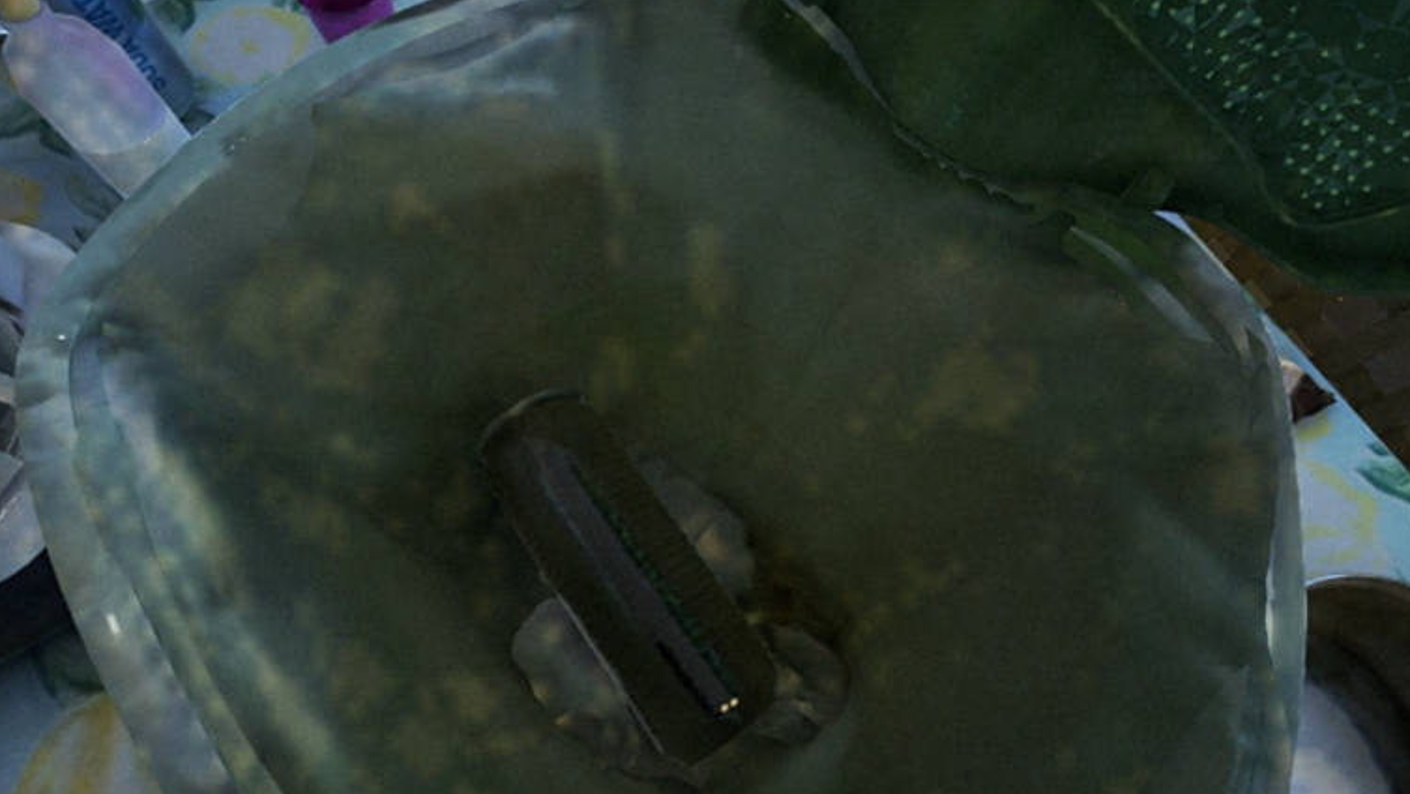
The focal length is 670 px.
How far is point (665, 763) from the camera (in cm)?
26.5
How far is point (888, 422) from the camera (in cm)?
22.7
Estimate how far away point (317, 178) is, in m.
0.171
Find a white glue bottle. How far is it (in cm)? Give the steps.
Position in the image: (81, 64)
Endpoints: (46, 120), (120, 46)
Apparent span = √((120 - 46)² + (120 - 46)²) = 105 px
Physical span ≈ 5.0 cm
Distance = focal length × physical span / apparent span = 670 × 5.0 / 105 = 31.9 cm
